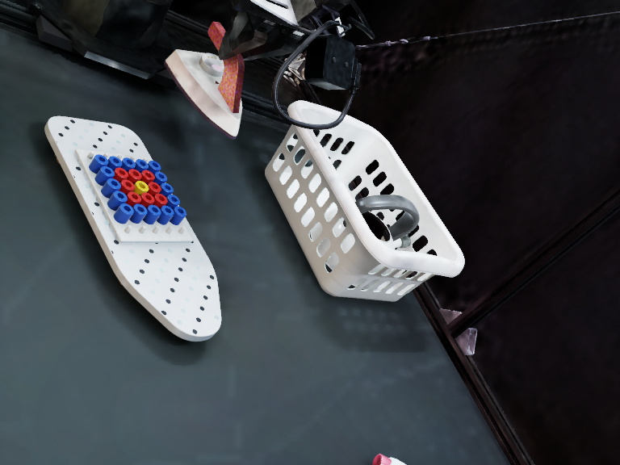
<question>Is the distance from the camera to the white basket near <310, 198> greater than the distance to the pegboard near <120, 178>? (Y/N)</question>
<answer>Y.</answer>
<question>Is the distance from the camera to the white toy ironing board near <152, 278> greater than the distance to the surface at <126, 102>? (Y/N)</question>
<answer>N.</answer>
<question>Is the distance from the camera to the surface at <481, 72> greater than the distance to the surface at <177, 348>? (Y/N)</question>
<answer>Y.</answer>
<question>Is the distance from the camera to the surface at <519, 119> greater than the distance to the surface at <244, 283>? (Y/N)</question>
<answer>Y.</answer>
<question>Is the distance from the camera to the surface at <265, 287> greater than the distance to the surface at <516, 5>? (Y/N)</question>
<answer>N.</answer>
<question>What's the distance between the surface at <516, 5> and the white basket near <310, 198>? No need to be exact.</question>
<answer>Approx. 0.42 m.</answer>
<question>Let me check the distance from the white toy ironing board near <152, 278> to the pegboard near <120, 178>. No need to be exact.</question>
<answer>Approx. 0.11 m.</answer>
<question>Estimate, in the real 3D scene, the distance from the surface at <481, 72> to the surface at <265, 287>. No need to be exact.</question>
<answer>Approx. 0.48 m.</answer>
